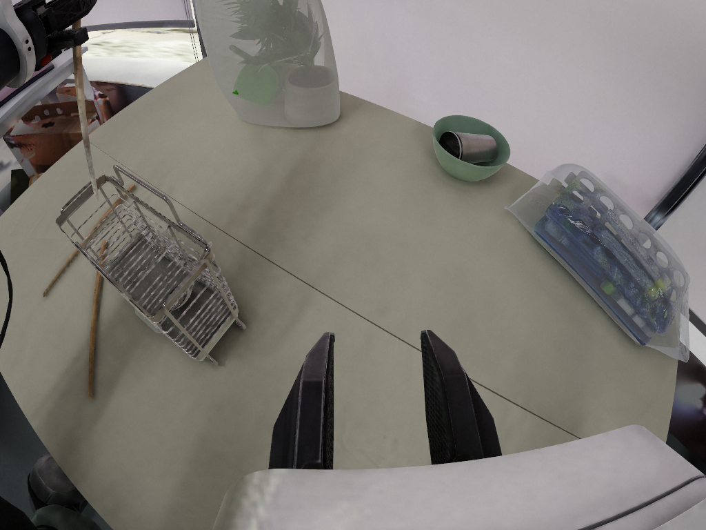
### how far away is the wooden chopstick located at 82,114 from the camera in this shot
In centimeters, please.
25.8

### In the actual world, the silver wire basket located at 142,258 is how far from the clear plastic bag located at 571,194? In centimeters, please.
59.6

### From this vantage point, how far off is the clear plastic bag located at 571,194? In centimeters, please.
43.7

### Depth of the silver wire basket located at 142,258 from the viewer? In centimeters, please.
43.4

### From this vantage point, how far off is the spot at pixel 299,467? In centimeters, please.
7.6

### Work out how far the wooden chopstick located at 82,114 is from the spot at pixel 1,445. In centimeters, please.
156.9

### how much farther is the spot at pixel 51,124 compared to the spot at pixel 287,138
In centimeters, please.
55.3

